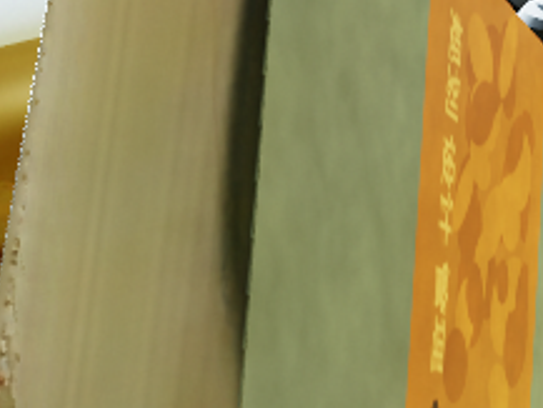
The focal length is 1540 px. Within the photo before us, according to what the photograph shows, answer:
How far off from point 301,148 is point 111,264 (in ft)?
0.109

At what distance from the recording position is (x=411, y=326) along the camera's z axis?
0.904ft

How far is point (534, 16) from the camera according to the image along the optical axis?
572 millimetres

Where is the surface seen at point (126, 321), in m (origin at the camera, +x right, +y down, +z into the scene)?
(-0.021, 0.017, 0.225)

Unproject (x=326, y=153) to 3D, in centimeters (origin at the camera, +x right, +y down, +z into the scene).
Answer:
(0.9, -0.8, 24.3)

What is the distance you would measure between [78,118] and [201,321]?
39 mm

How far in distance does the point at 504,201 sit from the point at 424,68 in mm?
54

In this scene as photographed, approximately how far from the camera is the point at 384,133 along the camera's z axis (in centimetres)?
26.5

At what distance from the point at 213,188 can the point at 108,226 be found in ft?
0.058

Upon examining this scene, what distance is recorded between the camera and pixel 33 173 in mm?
237

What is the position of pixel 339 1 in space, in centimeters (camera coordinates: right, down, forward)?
(1.1, -3.2, 24.9)

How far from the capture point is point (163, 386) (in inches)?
8.65

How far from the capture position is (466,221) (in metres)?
0.305

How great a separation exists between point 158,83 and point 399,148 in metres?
0.057

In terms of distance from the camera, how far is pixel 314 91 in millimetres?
239

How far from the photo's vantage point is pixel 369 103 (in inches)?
10.21

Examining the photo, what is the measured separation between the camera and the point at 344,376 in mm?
247

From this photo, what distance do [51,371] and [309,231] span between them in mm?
44
